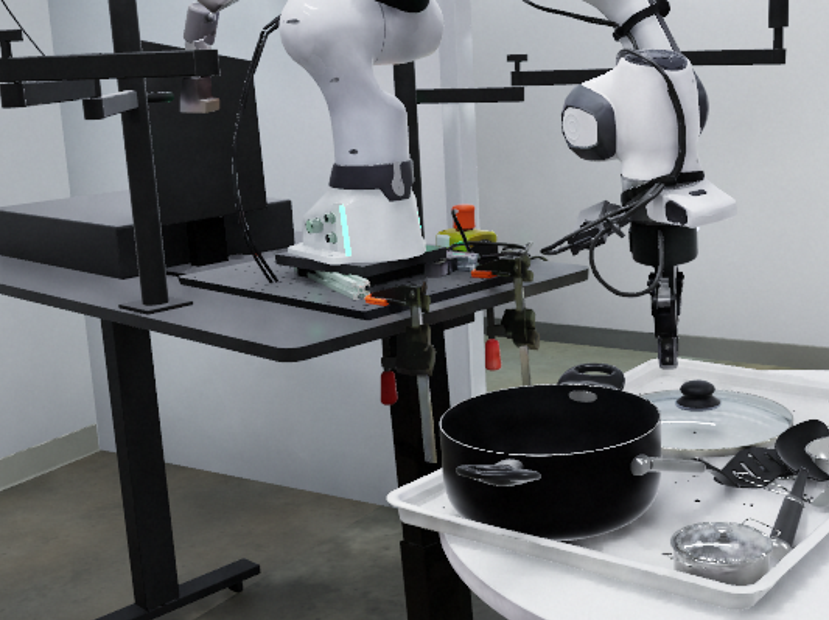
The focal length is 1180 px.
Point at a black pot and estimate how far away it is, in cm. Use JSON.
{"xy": [543, 473], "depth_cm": 119.0}
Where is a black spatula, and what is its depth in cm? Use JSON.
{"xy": [702, 465], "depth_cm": 127.5}
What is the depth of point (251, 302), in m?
1.731
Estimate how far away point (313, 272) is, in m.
1.816
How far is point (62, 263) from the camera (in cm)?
207.6
